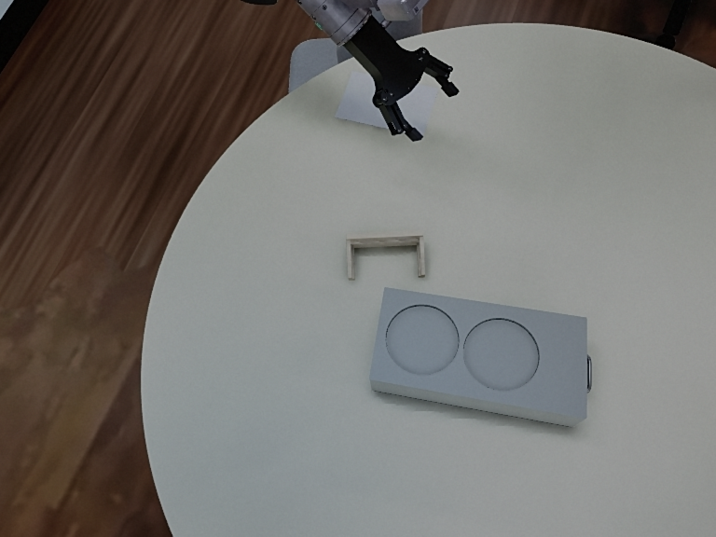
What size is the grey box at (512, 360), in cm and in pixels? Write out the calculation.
Physical size ≈ 25.4 cm
Edges: (375, 338), (591, 374)
Size in pixels = √((591 − 375)² + (374 − 338)²) = 219 px
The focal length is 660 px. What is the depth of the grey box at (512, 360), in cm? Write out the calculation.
Distance from the camera = focal length × physical size / size in pixels = 660 × 25.4 / 219 = 76.5 cm
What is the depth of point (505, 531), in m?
0.78
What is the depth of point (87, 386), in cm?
170.1
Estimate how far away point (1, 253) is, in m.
1.88
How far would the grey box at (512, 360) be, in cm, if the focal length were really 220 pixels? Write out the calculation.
Distance from the camera = focal length × physical size / size in pixels = 220 × 25.4 / 219 = 25.5 cm
